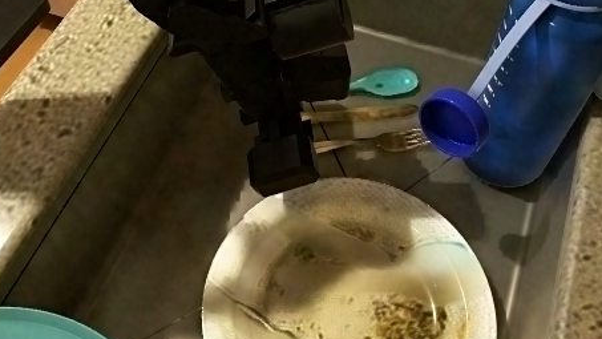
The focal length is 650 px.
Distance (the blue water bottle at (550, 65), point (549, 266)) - 16.8 cm
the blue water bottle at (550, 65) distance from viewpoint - 52.7 cm
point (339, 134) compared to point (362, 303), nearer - point (362, 303)
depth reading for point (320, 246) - 66.2 cm
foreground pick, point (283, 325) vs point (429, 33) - point (283, 325)
